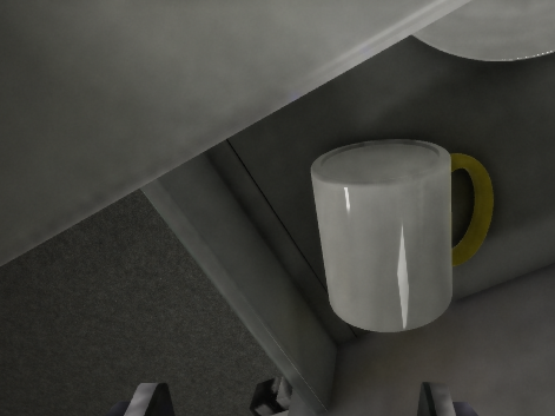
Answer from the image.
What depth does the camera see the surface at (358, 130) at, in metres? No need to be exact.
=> approx. 0.29 meters
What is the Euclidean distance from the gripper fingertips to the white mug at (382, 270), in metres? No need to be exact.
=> approx. 0.12 meters
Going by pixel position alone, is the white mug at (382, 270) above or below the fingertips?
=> above
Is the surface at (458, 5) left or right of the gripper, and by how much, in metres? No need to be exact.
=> right 0.03 meters
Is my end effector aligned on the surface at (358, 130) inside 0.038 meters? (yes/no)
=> yes
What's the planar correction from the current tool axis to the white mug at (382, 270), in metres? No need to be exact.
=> right 0.04 meters, then down 0.04 meters
